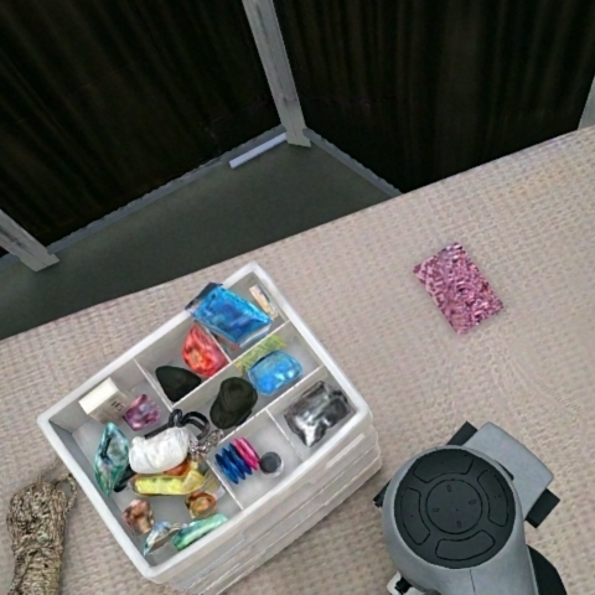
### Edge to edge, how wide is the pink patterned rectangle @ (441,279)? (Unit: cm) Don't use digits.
six centimetres

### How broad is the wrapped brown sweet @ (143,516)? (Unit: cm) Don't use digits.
two centimetres

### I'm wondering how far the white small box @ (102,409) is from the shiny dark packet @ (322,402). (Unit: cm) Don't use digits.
seventeen centimetres

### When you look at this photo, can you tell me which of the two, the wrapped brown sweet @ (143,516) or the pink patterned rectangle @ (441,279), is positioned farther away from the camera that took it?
the pink patterned rectangle

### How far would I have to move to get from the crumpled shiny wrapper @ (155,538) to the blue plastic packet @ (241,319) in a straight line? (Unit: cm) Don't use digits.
eighteen centimetres

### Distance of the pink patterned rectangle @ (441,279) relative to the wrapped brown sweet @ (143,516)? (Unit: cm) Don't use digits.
forty-two centimetres

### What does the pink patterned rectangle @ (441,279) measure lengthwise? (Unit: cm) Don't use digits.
nine centimetres

